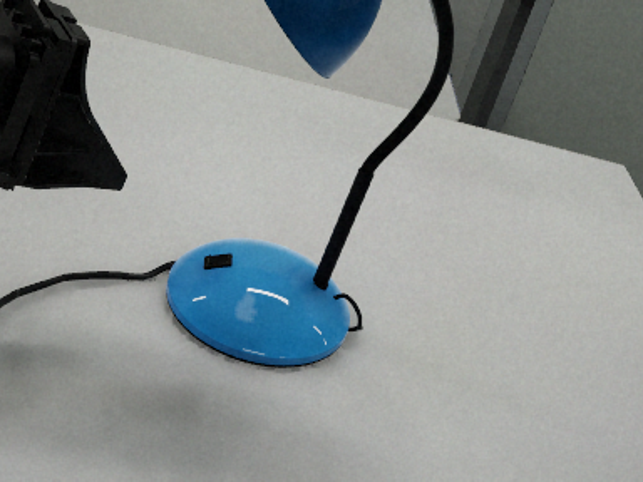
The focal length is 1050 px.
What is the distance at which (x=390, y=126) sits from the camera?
1.180m

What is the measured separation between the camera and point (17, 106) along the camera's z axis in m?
0.572

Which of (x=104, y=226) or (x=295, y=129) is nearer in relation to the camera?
(x=104, y=226)

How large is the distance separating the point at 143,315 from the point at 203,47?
0.553m

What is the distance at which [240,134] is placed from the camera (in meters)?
1.055

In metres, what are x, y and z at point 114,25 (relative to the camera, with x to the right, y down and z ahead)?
(-0.240, -0.250, 1.211)

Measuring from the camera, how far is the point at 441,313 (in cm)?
87.1

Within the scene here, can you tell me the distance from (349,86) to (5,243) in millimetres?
576

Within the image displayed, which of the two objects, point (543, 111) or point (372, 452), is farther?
point (543, 111)

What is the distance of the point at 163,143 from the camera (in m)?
0.993

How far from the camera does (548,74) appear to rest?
1826mm

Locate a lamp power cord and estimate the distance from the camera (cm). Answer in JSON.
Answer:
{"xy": [5, 298], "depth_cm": 69.9}

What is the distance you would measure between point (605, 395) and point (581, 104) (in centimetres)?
103.9

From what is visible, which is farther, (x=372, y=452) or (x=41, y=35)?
(x=372, y=452)

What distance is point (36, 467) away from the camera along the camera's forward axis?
0.605 metres

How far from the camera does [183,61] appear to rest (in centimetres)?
117.5

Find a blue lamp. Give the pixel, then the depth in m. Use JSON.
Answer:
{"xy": [270, 303], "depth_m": 0.753}

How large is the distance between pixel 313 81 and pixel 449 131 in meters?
0.171

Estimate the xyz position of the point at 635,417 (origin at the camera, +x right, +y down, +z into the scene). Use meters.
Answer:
(0.246, 0.138, 0.820)
